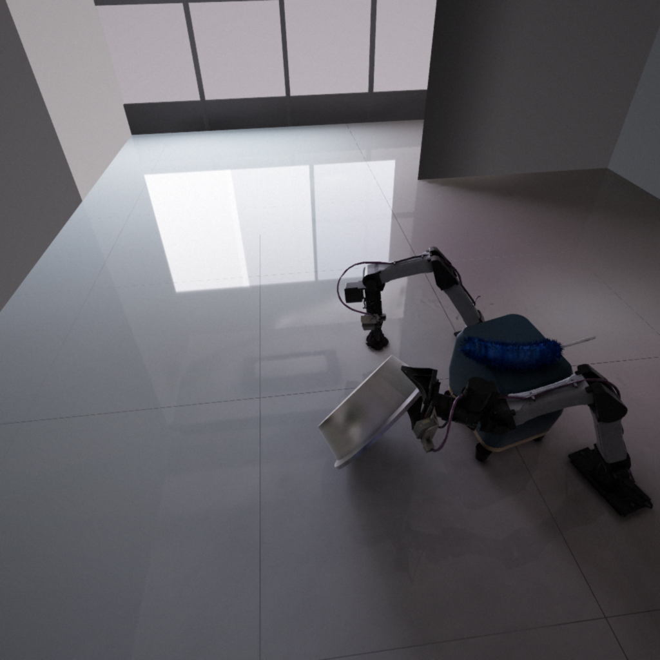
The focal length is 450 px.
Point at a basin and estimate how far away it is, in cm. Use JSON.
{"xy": [362, 410], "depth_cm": 115.3}
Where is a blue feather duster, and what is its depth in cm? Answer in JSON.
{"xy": [552, 351], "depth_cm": 124.2}
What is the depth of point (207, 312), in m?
2.00
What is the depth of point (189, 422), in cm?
152.3
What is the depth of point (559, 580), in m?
1.12
